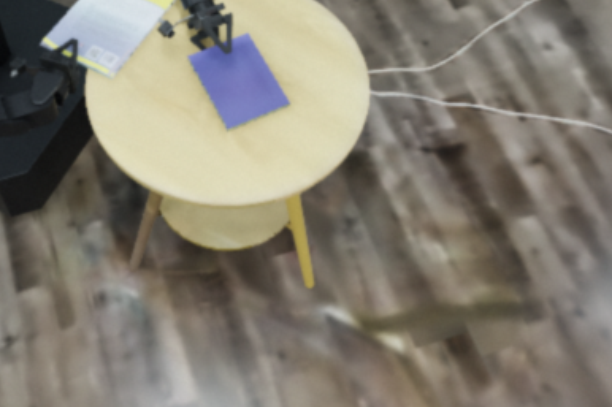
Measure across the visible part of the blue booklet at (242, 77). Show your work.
True size: about 15.1 cm
Edge pixels: (207, 97), (267, 64)
Size in pixels = sqrt((267 - 207)^2 + (97 - 64)^2) = 68 px
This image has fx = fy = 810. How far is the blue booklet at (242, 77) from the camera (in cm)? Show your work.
Depth = focal length * true size / size in pixels = 810 * 15.1 / 68 = 179.9 cm
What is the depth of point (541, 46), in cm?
272.1
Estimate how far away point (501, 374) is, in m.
2.15
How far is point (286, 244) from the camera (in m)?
2.34
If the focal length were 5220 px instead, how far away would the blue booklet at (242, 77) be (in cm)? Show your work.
Depth = focal length * true size / size in pixels = 5220 * 15.1 / 68 = 1159.1 cm
